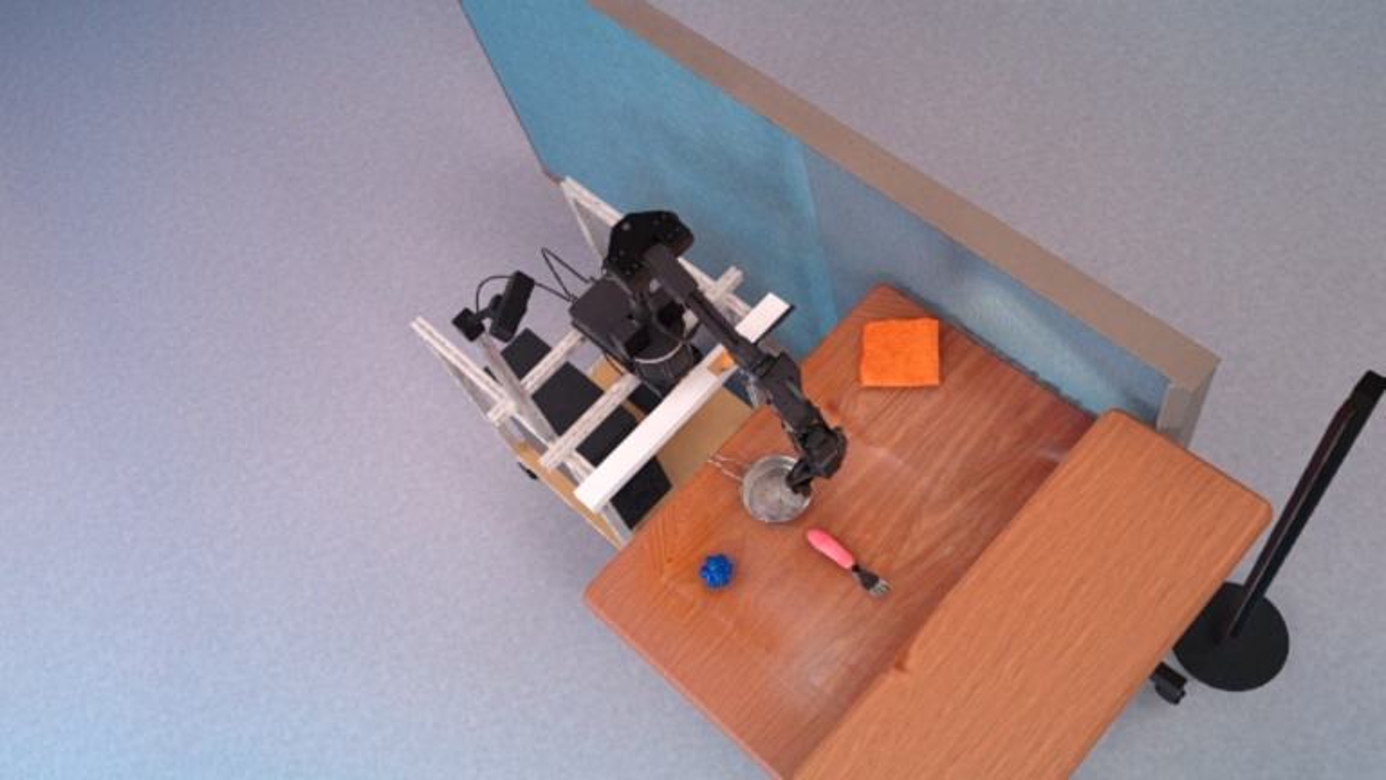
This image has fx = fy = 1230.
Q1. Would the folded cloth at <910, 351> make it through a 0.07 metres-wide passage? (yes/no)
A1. No.

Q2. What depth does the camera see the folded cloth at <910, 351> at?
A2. About 1.8 metres.

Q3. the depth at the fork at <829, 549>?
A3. About 1.6 metres.

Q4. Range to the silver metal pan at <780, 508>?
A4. About 1.7 metres.

